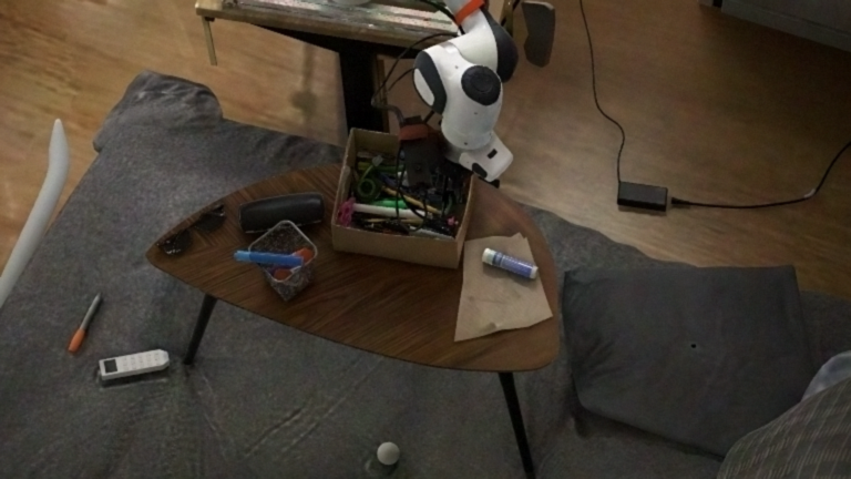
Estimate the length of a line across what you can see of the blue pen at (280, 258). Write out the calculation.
Actual size ≈ 9.4 cm
Opposite edges: (249, 256), (302, 261)
Apparent size = √((302 - 249)² + (261 - 256)²) = 53 px
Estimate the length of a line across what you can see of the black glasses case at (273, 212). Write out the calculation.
Actual size ≈ 15.8 cm
Opposite edges: (238, 218), (324, 205)
Apparent size = √((324 - 238)² + (218 - 205)²) = 87 px
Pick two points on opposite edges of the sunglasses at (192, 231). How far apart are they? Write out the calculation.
Actual size ≈ 13.0 cm
Opposite edges: (164, 251), (223, 211)
Apparent size = √((223 - 164)² + (251 - 211)²) = 71 px
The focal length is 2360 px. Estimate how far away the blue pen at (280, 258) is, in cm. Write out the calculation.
Depth = focal length × actual size / apparent size = 2360 × 9.4 / 53 = 418.6 cm
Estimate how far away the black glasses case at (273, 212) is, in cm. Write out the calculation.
Depth = focal length × actual size / apparent size = 2360 × 15.8 / 87 = 428.6 cm
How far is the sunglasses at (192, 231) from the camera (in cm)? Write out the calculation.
Depth = focal length × actual size / apparent size = 2360 × 13.0 / 71 = 432.1 cm
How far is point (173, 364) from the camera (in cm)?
472.7
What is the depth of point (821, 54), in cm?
557.0
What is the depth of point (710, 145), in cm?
545.0
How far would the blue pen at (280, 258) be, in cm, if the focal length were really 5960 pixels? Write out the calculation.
Depth = focal length × actual size / apparent size = 5960 × 9.4 / 53 = 1057.1 cm
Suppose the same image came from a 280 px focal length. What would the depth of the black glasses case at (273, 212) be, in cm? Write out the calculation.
Depth = focal length × actual size / apparent size = 280 × 15.8 / 87 = 50.9 cm
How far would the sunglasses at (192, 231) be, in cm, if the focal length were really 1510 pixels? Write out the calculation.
Depth = focal length × actual size / apparent size = 1510 × 13.0 / 71 = 276.5 cm
